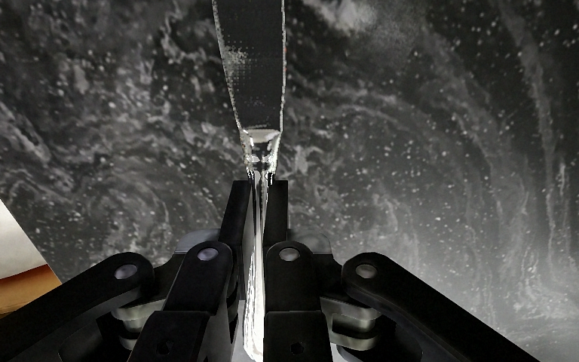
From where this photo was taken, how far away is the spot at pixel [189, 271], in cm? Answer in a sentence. It's roughly 8.7 centimetres from the lens.
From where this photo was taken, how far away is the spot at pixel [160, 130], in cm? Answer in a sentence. It's roughly 16.0 centimetres from the lens.
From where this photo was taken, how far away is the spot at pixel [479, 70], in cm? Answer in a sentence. It's roughly 15.1 centimetres from the lens.
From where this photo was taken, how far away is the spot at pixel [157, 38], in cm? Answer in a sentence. It's roughly 14.2 centimetres from the lens.
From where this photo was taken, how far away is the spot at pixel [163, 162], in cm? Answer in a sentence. It's roughly 16.7 centimetres from the lens.
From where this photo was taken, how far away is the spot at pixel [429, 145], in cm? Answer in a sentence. It's roughly 16.7 centimetres from the lens.
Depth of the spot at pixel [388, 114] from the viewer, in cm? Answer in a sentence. I'd estimate 15.9 centimetres.
